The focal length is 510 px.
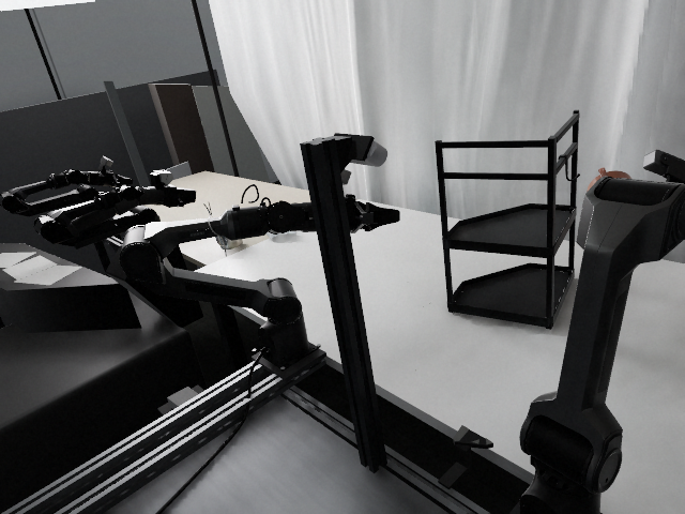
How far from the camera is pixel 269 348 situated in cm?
103.2

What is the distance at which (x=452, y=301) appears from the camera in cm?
112.6

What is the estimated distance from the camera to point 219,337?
265.3cm

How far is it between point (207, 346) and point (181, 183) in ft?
2.85

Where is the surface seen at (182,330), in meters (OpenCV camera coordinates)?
(-0.558, 0.255, 1.767)

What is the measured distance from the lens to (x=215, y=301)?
0.96 metres

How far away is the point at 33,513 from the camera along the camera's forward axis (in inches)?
31.85

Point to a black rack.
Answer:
(531, 233)

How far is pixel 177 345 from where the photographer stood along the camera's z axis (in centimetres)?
173.4

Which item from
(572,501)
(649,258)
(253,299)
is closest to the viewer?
(649,258)

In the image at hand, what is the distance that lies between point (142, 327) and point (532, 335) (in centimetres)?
137.5

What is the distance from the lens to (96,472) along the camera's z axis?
860mm

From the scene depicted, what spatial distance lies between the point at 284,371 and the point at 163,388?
899mm

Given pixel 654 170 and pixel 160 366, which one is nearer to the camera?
pixel 654 170

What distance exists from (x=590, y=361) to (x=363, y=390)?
311mm

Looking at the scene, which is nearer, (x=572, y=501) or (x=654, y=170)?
(x=572, y=501)

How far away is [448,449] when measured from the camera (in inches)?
68.71

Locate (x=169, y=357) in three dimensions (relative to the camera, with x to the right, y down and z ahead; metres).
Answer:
(-0.588, 0.340, 1.724)
